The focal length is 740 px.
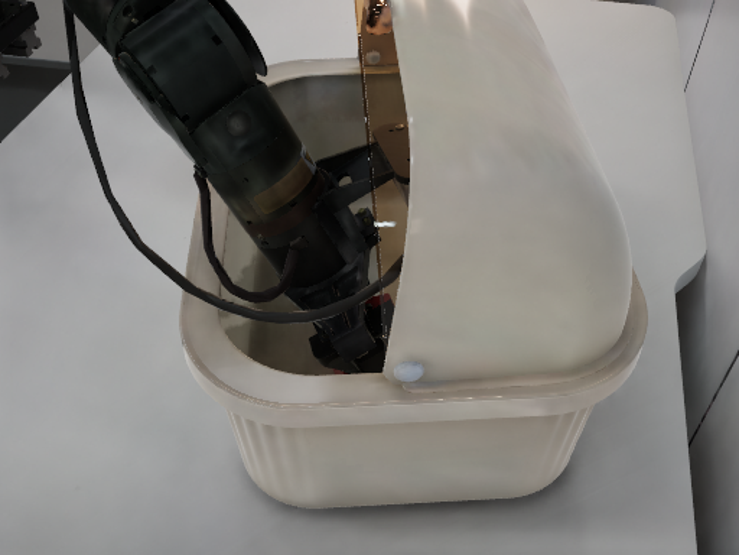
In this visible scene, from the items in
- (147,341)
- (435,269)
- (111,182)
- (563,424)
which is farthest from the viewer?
(111,182)

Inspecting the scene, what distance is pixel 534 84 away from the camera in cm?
37.5

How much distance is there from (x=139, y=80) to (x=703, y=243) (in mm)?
500

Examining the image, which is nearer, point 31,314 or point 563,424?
point 563,424

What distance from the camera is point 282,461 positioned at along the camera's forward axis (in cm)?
42.7

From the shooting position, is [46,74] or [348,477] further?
[46,74]

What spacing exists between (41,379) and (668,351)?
1.549 ft

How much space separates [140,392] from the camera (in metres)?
0.54

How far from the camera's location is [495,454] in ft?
1.40

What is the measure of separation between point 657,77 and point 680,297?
287 millimetres

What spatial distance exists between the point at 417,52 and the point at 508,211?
0.324 feet

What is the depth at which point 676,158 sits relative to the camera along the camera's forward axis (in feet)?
2.42

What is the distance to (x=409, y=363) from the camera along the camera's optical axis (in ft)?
1.18

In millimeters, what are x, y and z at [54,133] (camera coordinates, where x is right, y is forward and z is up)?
(-332, 778, 151)

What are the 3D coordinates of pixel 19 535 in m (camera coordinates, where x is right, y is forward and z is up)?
(-0.219, 0.462, -0.161)

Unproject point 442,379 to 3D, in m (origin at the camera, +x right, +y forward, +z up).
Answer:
(0.037, 0.374, -0.051)

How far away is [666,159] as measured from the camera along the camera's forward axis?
736 millimetres

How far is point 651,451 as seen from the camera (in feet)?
1.64

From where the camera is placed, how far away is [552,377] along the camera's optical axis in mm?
375

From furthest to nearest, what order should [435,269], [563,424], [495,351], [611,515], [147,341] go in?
[147,341] → [611,515] → [563,424] → [495,351] → [435,269]

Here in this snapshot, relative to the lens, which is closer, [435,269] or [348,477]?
[435,269]

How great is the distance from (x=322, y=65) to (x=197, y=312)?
278 millimetres

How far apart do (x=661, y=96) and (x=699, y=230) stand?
227 millimetres
